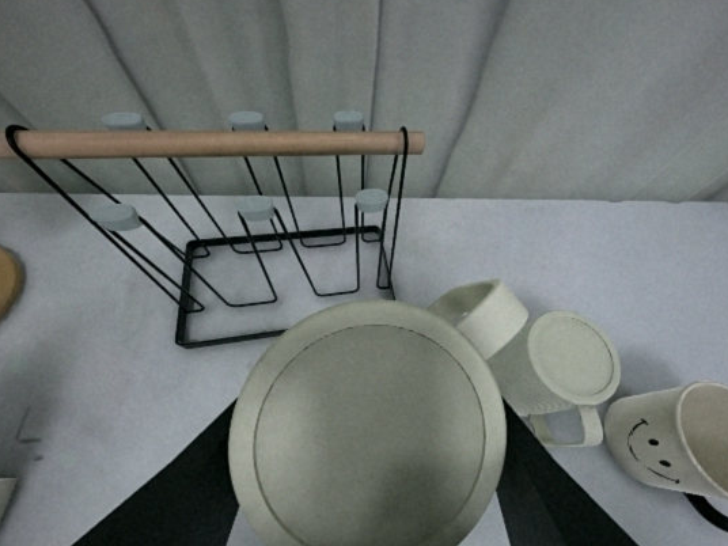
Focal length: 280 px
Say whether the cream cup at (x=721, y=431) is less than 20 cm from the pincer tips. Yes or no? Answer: no
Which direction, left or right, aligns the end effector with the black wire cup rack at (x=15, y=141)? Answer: My answer: left.
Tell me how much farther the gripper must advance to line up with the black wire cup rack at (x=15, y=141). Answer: That'd be 11.2 cm.
